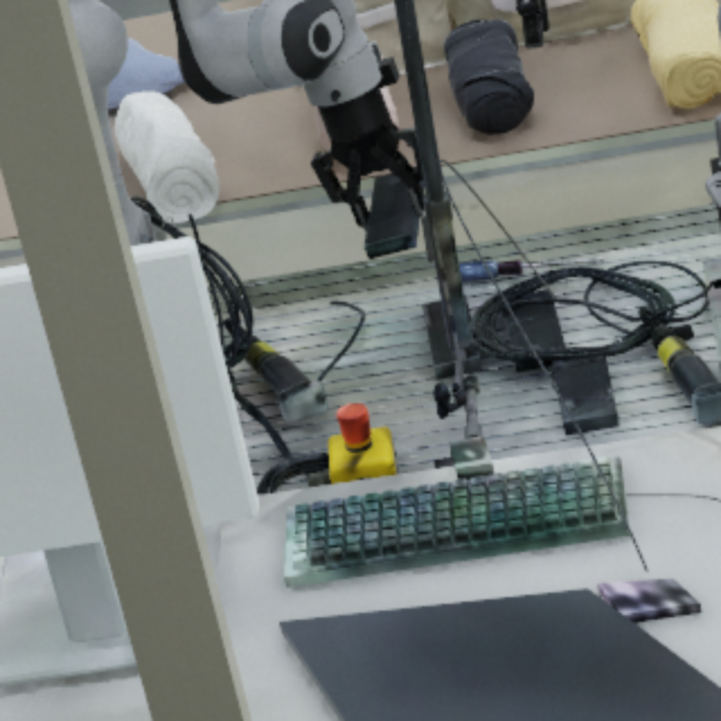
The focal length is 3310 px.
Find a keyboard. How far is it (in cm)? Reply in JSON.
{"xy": [417, 521], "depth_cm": 347.0}
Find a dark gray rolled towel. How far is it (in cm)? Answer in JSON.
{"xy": [481, 95], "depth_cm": 400.5}
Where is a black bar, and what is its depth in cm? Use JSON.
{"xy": [395, 230], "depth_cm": 383.0}
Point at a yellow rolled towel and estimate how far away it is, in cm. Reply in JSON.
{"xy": [663, 21], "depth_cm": 404.4}
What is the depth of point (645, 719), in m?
3.099
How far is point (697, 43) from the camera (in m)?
3.968
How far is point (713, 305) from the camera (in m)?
3.833
